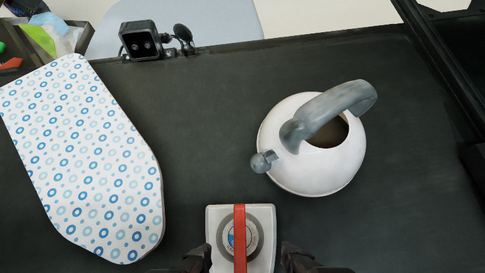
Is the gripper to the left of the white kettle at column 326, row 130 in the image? Yes
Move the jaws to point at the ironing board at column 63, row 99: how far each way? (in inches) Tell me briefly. 8.7 in left and 5.4 in up, roughly.
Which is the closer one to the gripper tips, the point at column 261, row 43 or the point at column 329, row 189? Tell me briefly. That would be the point at column 329, row 189.
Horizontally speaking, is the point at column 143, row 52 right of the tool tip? No
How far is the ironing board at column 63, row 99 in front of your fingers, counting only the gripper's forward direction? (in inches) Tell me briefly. The ironing board at column 63, row 99 is 3.6 in ahead.
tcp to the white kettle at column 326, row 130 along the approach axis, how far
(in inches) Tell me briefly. Around 4.4 in forward.
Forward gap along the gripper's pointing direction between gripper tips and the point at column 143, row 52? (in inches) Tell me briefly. 5.6 in from the fingertips.
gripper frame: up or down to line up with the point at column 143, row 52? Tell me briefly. Shift up.
